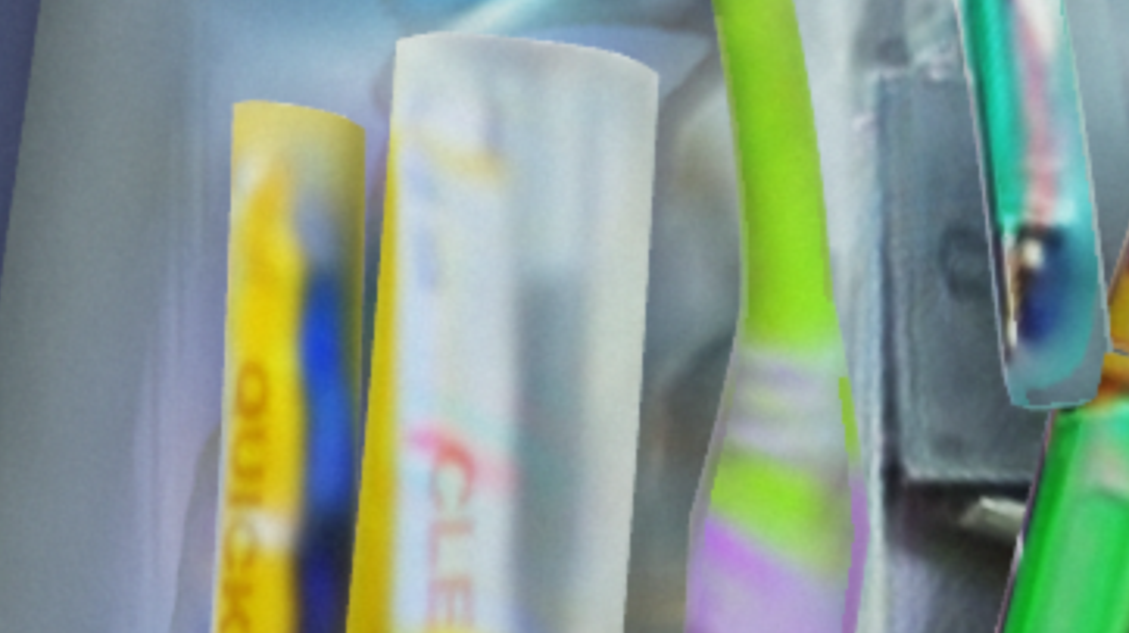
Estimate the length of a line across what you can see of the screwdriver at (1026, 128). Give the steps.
Physical span ≈ 1.3 cm
Endpoints: (976, 135), (1084, 120)
Span in pixels = √((1084 − 976)² + (135 − 120)²) = 109 px
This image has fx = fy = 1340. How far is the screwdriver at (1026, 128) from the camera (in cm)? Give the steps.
Distance = focal length × physical span ÷ span in pixels = 1340 × 1.3 ÷ 109 = 16.0 cm
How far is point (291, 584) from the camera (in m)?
0.15
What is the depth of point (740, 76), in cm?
10.9
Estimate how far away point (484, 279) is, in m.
0.15
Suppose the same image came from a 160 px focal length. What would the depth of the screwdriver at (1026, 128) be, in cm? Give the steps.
Distance = focal length × physical span ÷ span in pixels = 160 × 1.3 ÷ 109 = 1.9 cm
